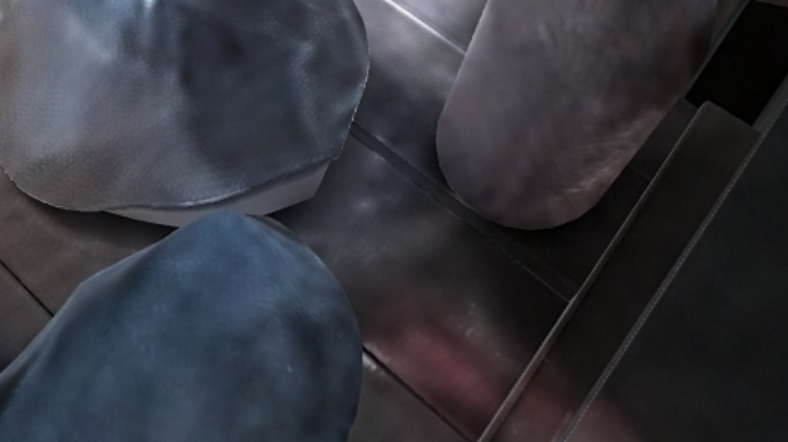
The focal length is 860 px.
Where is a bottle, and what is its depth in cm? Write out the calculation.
Pixel: (549, 127)
Endpoints: (474, 33), (667, 112)
Apparent size = sqrt((667 - 474)**2 + (112 - 33)**2) = 209 px
Physical size ~ 5.2 cm
Distance = focal length * physical size / apparent size = 860 * 5.2 / 209 = 21.4 cm
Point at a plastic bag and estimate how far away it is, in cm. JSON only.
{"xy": [151, 36], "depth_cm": 23.8}
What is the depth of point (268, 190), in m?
0.231
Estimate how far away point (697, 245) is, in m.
0.244
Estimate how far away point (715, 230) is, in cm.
24.7
